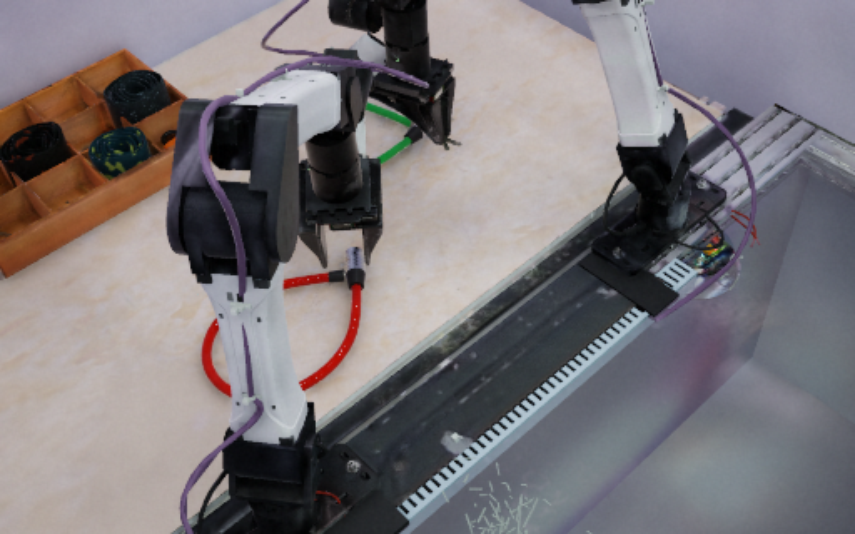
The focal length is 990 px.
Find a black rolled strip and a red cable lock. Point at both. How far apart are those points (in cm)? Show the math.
Black rolled strip: pixel (137, 95), depth ≈ 142.0 cm
Red cable lock: pixel (358, 259), depth ≈ 124.1 cm
Gap in the image plane ≈ 40.6 cm
Depth gap = 142.0 − 124.1 = 17.9 cm
Total distance = √(gap in the image plane² + depth gap²) = √(40.6² + 17.9²) = 44.4 cm
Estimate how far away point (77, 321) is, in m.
1.227
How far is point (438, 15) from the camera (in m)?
1.640
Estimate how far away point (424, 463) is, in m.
1.068
